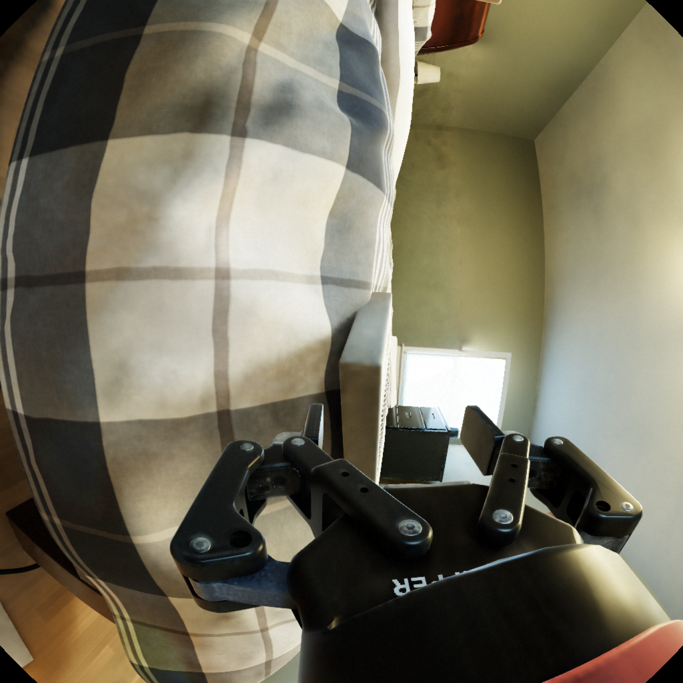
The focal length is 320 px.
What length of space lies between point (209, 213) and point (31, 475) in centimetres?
19.6

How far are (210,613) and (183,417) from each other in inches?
7.20

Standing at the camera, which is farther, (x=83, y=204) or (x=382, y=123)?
(x=382, y=123)

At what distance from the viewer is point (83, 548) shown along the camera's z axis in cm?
12.8

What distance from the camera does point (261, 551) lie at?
2.42 inches

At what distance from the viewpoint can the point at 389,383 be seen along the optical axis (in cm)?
77.2

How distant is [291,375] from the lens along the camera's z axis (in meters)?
0.187

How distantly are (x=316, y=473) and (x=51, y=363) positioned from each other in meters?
0.148

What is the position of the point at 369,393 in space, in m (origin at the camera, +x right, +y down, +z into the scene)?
(0.015, 0.028, 0.171)

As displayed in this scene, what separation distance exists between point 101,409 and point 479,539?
172 millimetres

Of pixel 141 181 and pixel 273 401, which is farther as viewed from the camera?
pixel 273 401

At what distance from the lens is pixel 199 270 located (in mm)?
135

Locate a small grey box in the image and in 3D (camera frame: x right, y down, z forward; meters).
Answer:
(368, 449), at (0.017, 0.069, 0.194)

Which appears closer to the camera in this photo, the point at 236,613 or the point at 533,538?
the point at 533,538

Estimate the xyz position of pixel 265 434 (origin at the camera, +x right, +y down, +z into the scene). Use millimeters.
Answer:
(-45, 55, 176)

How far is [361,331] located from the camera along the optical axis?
19.3cm

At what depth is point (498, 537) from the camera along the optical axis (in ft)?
0.198

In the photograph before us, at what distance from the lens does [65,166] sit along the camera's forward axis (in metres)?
0.100
